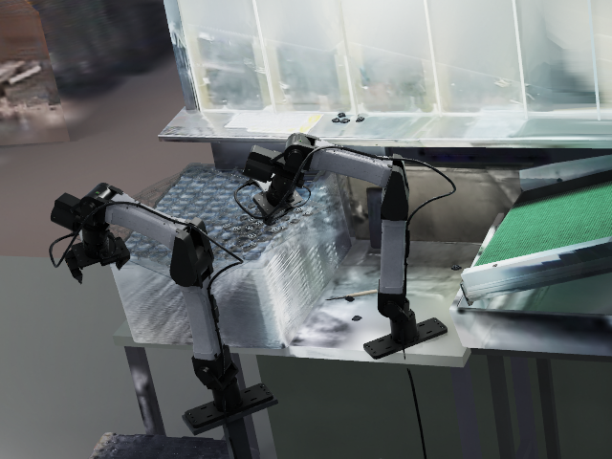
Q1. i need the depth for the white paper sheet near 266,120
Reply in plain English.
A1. 4.15 m.

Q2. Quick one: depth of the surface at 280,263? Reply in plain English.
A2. Estimated at 3.85 m.

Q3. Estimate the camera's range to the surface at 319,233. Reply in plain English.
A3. It's roughly 4.07 m from the lens.

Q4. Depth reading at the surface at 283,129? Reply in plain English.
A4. Approximately 4.09 m.

